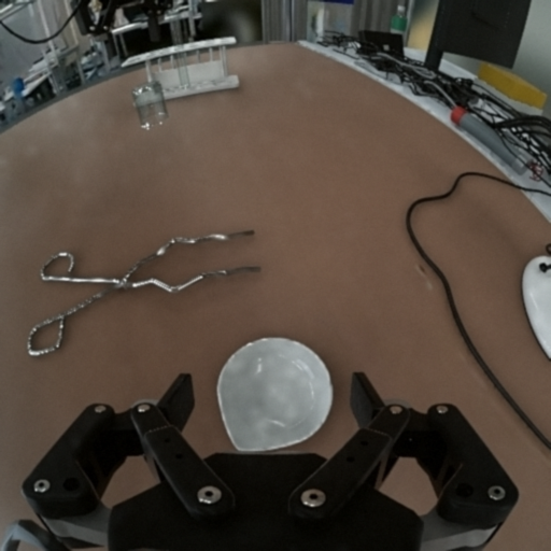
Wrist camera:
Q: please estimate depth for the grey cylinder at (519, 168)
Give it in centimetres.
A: 31.4 cm
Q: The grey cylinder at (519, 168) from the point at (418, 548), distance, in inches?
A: 20.0 in
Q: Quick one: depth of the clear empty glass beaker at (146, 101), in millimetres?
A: 354 mm
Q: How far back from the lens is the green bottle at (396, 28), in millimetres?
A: 712 mm
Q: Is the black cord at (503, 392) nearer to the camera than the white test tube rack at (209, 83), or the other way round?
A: the black cord
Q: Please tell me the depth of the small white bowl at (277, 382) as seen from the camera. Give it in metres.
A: 0.177 m
